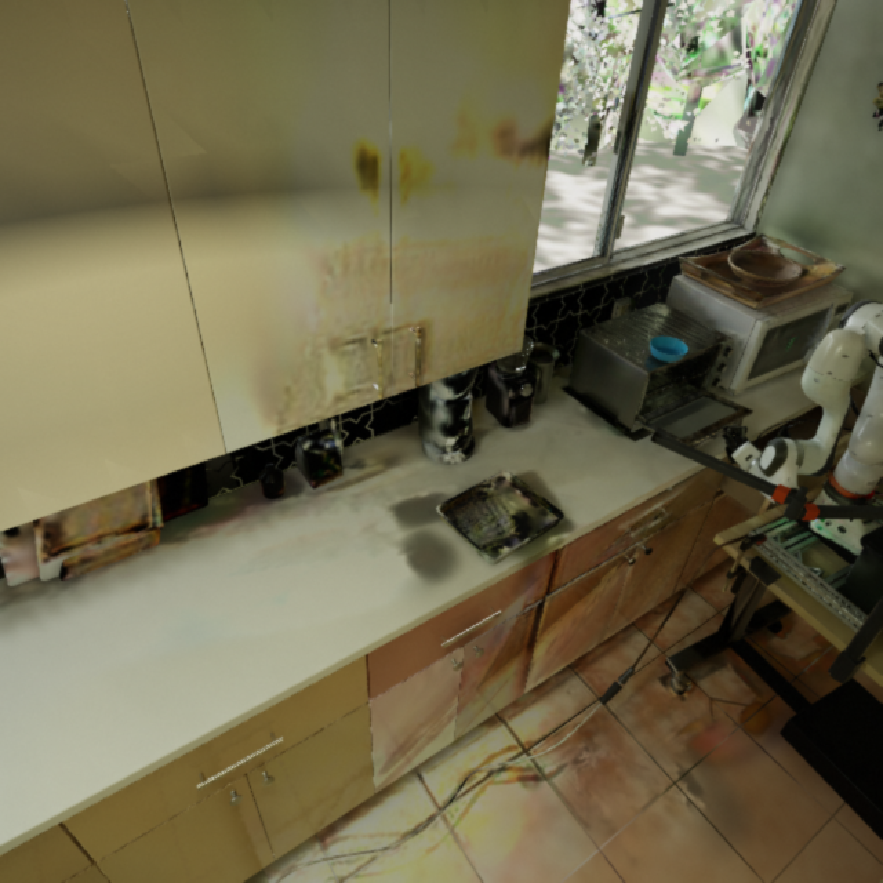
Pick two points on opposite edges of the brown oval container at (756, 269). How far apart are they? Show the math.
Physical size ≈ 24.5 cm
Edges: (728, 262), (799, 276)
Size in the image = √((799 − 728)² + (276 − 262)²) = 72 px
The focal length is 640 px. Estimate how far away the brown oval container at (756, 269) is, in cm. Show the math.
Distance from the camera = focal length × physical size ÷ size in the image = 640 × 24.5 ÷ 72 = 217.8 cm
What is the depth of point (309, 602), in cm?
155.1
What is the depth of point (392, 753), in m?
1.89
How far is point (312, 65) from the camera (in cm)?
98.6
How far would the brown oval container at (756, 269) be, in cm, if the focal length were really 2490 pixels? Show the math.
Distance from the camera = focal length × physical size ÷ size in the image = 2490 × 24.5 ÷ 72 = 847.3 cm
